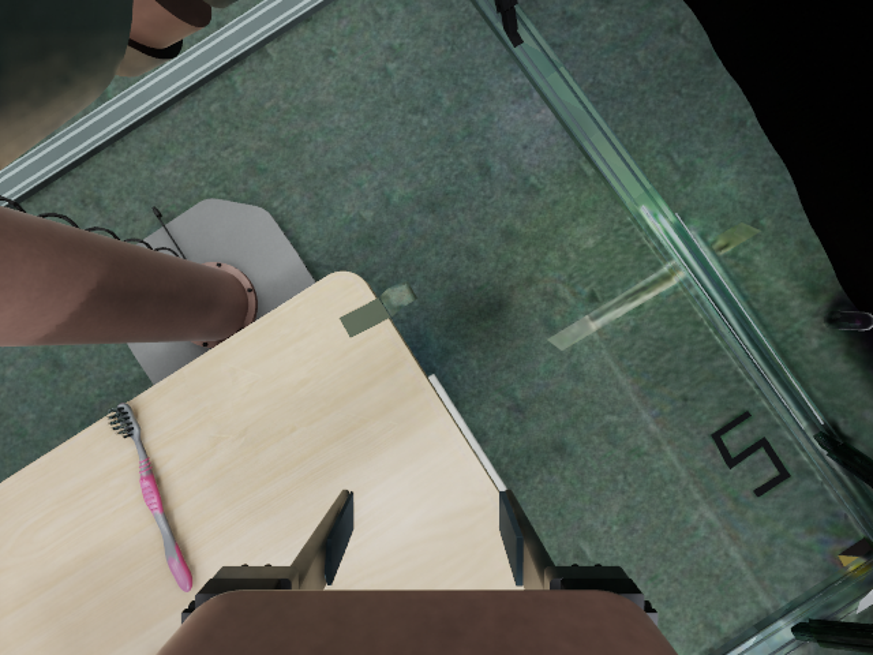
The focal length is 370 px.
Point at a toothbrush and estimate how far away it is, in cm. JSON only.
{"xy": [146, 478], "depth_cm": 33.2}
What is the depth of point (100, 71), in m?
0.046
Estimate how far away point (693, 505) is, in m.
0.913
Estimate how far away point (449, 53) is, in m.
0.941
